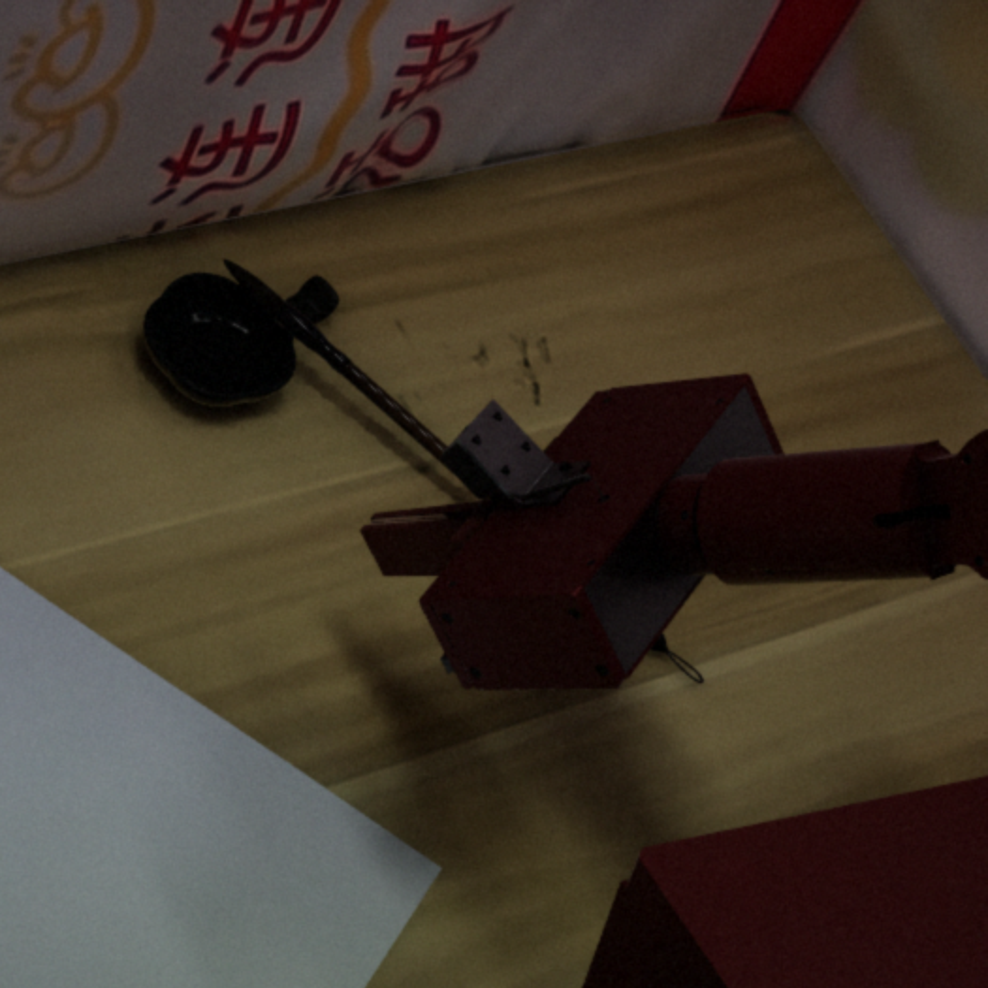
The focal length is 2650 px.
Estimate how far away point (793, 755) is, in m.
1.180
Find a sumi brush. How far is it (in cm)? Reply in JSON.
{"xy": [328, 352], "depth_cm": 118.6}
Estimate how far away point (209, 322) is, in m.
1.202
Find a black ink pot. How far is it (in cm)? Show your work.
Pixel: (215, 326)
Endpoints: (163, 290), (268, 396)
Span in pixels = √((268 − 163)² + (396 − 290)²) = 149 px
True span ≈ 6.9 cm
Depth = focal length × true span ÷ span in pixels = 2650 × 6.9 ÷ 149 = 122.7 cm
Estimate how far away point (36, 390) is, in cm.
115.8
